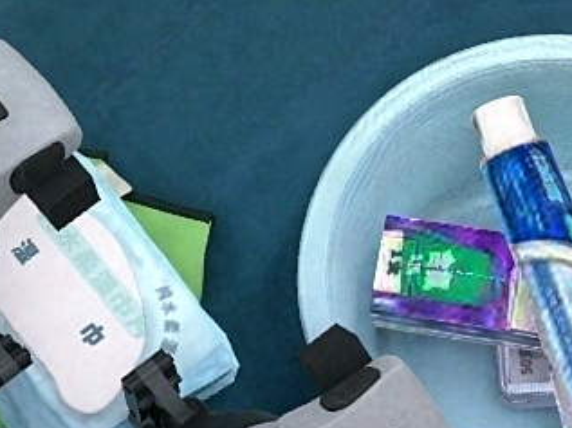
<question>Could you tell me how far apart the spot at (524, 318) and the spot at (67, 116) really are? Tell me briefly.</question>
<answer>A straight line from the spot at (524, 318) to the spot at (67, 116) would be 0.28m long.</answer>
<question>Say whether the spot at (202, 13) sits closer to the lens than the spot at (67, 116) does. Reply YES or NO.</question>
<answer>NO</answer>
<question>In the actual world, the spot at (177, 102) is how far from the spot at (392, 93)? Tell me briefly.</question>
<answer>The distance separating the spot at (177, 102) and the spot at (392, 93) is roughly 0.15m.</answer>
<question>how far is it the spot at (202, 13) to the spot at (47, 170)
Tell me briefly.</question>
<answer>The Euclidean distance from the spot at (202, 13) to the spot at (47, 170) measures 0.31m.</answer>
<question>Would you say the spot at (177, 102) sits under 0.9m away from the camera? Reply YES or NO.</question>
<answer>NO</answer>
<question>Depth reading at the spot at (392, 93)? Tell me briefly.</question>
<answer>The range from the camera to the spot at (392, 93) is 1.58m.</answer>
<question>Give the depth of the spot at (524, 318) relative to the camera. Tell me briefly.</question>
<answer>In this image, the depth of the spot at (524, 318) is roughly 1.55m.</answer>
